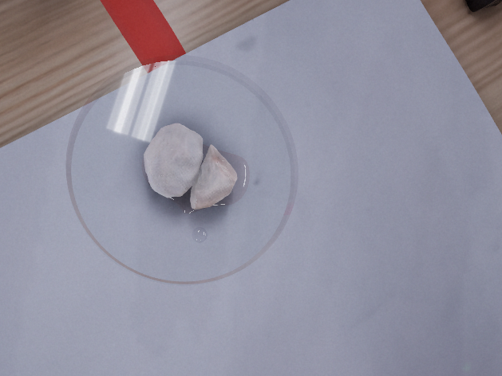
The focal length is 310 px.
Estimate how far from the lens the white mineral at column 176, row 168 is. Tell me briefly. Approximately 10.8 cm.
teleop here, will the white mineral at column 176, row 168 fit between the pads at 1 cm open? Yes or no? no
